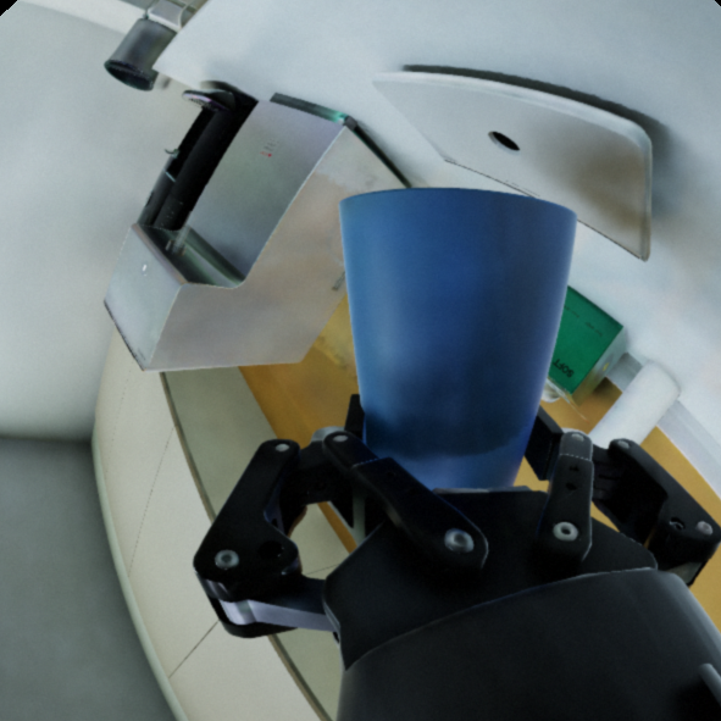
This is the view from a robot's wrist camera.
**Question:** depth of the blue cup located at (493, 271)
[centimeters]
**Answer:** 9.2

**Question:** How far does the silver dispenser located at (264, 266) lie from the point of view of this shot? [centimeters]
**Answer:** 44.2

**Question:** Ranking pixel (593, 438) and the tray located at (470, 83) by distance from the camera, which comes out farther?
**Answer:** pixel (593, 438)

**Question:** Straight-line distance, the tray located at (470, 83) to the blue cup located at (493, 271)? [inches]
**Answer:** 4.7

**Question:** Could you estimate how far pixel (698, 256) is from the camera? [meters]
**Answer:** 0.135

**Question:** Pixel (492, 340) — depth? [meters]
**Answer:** 0.099

